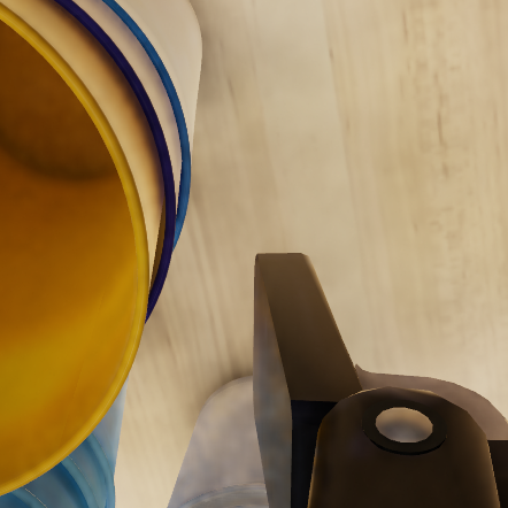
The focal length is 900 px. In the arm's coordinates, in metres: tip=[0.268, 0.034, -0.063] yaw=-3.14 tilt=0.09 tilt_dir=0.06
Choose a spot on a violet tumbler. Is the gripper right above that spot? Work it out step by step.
Violet tumbler: at (170, 147)
Going straight down, the gripper lands at: (141, 272)
Offset right in the image ≈ 0.000 m
Offset up in the image ≈ 0.009 m
Image right, in the arm's axes = (cos(yaw), sin(yaw)) = (cos(-3.14), sin(-3.14)) = (-1.000, -0.002)
Image up, in the arm's axes = (-sin(yaw), cos(yaw)) = (0.002, -1.000)
Move = offset right · image right + offset up · image up = 0.000 · (-1.000, -0.002) + 0.009 · (0.002, -1.000) = (0.000, -0.009) m
New position = tip + move = (0.268, 0.034) + (0.000, -0.009) = (0.268, 0.025) m
Distance to move = √(0.000² + (-0.009)²) = 0.009 m
Lined up (within 0.02 m)? 0.009 < 0.02, so yes
